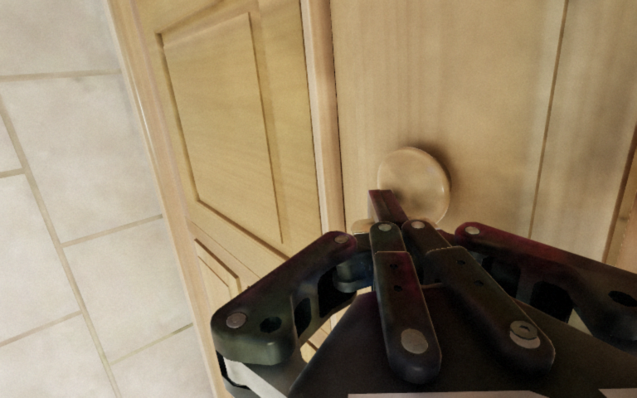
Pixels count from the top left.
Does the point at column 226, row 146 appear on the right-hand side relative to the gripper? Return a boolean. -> False
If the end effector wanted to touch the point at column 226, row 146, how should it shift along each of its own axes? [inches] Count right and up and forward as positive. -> -5.4, -1.5, 9.7
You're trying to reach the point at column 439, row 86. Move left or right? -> right
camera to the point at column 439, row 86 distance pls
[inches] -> 6.2
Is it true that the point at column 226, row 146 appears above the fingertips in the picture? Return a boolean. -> True
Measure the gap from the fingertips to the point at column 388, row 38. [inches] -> 3.4
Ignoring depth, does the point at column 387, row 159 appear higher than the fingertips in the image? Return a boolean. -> True
